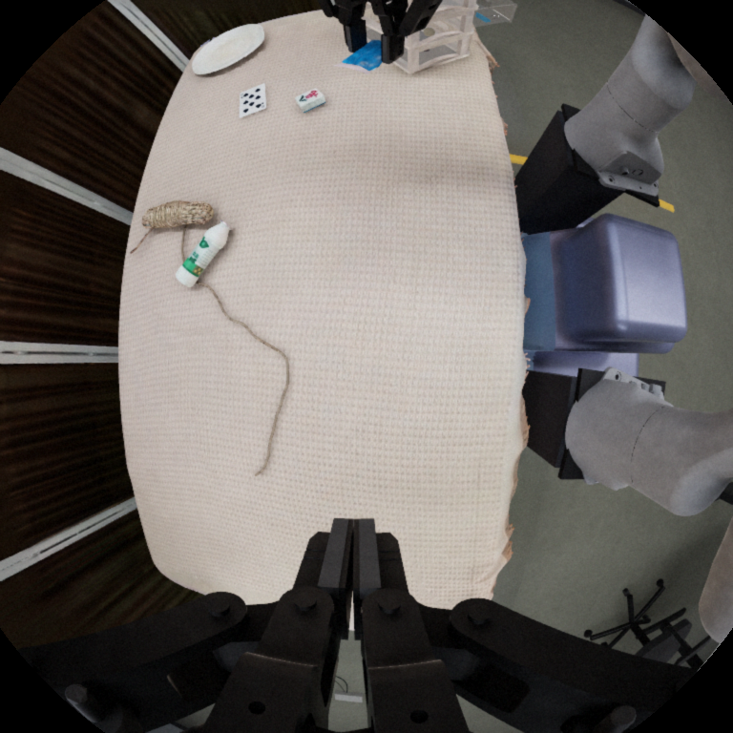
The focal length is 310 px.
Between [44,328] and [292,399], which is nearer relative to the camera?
[292,399]

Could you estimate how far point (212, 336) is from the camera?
44.1 cm

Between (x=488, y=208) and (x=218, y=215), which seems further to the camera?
(x=218, y=215)

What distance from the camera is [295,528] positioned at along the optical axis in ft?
1.453

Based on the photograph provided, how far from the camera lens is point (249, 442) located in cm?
44.3

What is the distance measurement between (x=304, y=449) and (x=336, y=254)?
281 mm

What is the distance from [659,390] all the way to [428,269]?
396 millimetres

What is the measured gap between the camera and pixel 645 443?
22.9 cm

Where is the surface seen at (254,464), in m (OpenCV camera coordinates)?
(-0.174, 0.152, 0.445)

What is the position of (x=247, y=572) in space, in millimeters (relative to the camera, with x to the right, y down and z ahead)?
(-222, 384, 461)

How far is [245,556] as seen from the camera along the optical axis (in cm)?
45.9

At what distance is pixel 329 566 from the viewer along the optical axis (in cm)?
6.8

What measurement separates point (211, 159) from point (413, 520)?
0.704 m

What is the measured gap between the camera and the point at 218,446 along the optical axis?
0.450 m

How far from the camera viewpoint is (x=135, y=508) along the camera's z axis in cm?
73.7

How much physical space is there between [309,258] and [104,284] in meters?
0.868

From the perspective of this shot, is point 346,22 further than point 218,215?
No

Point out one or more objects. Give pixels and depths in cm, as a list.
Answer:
- playing card (251, 103): 41.4 cm
- white plate (211, 59): 41.8 cm
- blue packet (366, 62): 19.5 cm
- camouflage rope (162, 213): 40.0 cm
